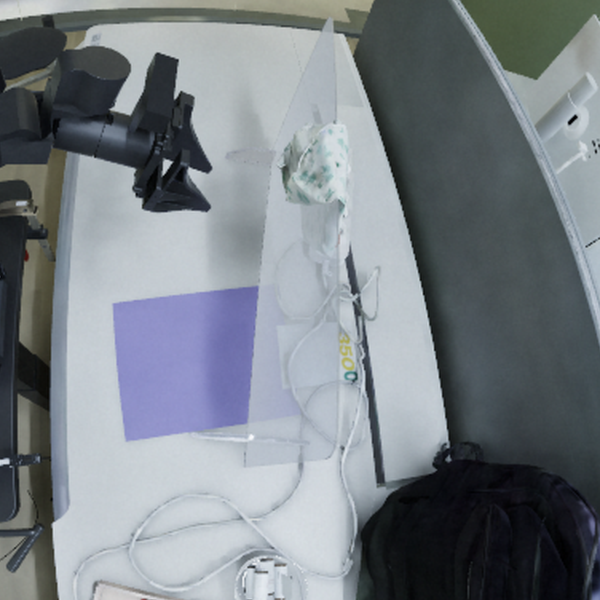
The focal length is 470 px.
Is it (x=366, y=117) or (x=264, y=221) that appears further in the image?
(x=366, y=117)

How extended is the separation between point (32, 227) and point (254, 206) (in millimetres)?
473

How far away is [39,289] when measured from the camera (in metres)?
1.49

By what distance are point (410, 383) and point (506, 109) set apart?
1.816 ft

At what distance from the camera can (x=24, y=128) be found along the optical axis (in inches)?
14.59

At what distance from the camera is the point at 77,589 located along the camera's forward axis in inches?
24.33

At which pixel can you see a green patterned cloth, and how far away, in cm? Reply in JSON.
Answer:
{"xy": [318, 165], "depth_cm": 56.1}

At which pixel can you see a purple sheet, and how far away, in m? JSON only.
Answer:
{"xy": [189, 353], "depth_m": 0.823}

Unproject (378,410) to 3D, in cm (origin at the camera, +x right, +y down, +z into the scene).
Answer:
(15.4, 21.0, 87.6)

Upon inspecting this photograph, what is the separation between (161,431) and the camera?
75.9 centimetres

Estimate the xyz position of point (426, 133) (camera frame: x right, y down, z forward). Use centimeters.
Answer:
(29.8, -38.3, 101.4)

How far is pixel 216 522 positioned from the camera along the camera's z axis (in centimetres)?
72.0

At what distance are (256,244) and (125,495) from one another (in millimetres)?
542

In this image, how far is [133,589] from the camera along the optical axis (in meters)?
0.64

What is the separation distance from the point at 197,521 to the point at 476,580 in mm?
464

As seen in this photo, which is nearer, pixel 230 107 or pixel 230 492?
pixel 230 492

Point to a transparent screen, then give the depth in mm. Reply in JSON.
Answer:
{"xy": [303, 272], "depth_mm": 622}

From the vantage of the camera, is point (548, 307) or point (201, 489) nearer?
point (548, 307)

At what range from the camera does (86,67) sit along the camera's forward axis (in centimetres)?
36.5

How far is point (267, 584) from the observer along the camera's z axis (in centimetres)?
65.1
